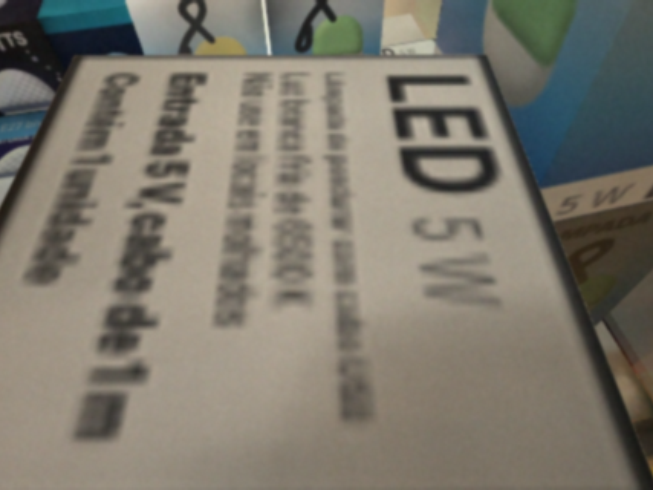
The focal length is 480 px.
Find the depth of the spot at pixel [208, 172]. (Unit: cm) 5.5 cm
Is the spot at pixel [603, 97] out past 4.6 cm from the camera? yes
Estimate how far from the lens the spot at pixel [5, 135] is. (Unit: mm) 315 mm
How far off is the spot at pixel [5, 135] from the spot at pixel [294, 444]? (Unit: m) 0.364 m
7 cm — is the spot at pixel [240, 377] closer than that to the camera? yes
